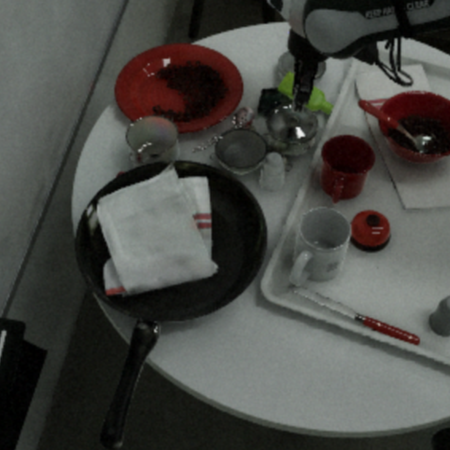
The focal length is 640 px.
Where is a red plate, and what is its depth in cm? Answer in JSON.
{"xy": [139, 85], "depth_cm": 132.0}
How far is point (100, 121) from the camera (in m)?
1.268
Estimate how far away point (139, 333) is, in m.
0.936
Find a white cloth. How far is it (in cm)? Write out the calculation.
Position in the image: (162, 252)
Opposite edges: (150, 178), (162, 287)
Size in pixels = √((162 − 150)² + (287 − 178)²) = 110 px
Actual size ≈ 17.4 cm
Distance = focal length × actual size ÷ size in pixels = 640 × 17.4 ÷ 110 = 101.2 cm
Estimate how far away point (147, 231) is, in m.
1.013
